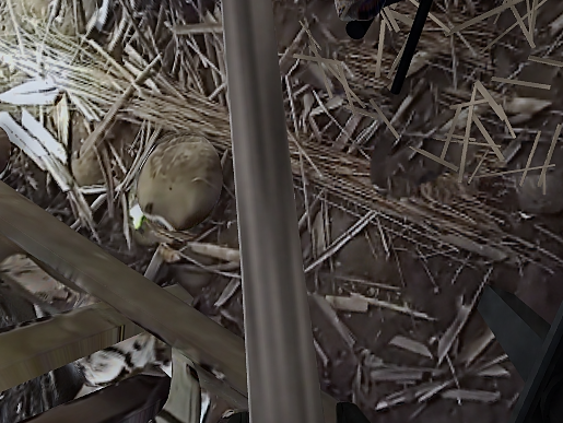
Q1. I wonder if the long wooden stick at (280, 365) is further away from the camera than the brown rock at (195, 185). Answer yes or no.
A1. no

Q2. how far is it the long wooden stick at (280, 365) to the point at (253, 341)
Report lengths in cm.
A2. 0.7

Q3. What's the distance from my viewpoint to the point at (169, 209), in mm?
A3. 742

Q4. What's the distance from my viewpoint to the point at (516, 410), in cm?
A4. 32.2

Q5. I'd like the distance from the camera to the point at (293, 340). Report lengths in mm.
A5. 81

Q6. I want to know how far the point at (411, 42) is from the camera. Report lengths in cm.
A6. 61.4

